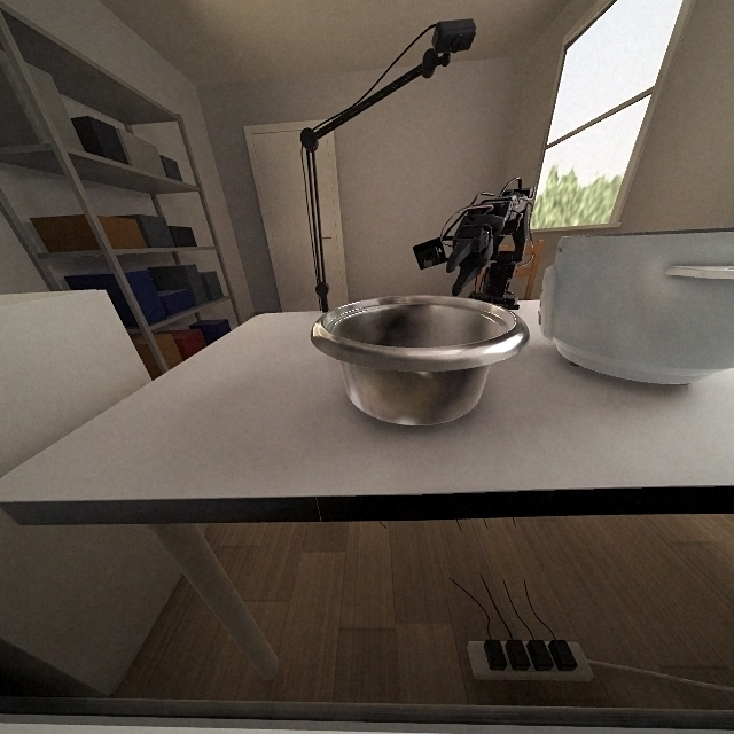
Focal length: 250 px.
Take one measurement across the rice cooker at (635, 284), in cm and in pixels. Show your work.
Physical size ≈ 16.7 cm
Opposite edges: (635, 231), (635, 380)
Size in the image = 380 - 231 = 149 px
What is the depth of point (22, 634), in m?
0.423
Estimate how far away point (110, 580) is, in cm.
56.2
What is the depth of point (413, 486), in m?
0.198
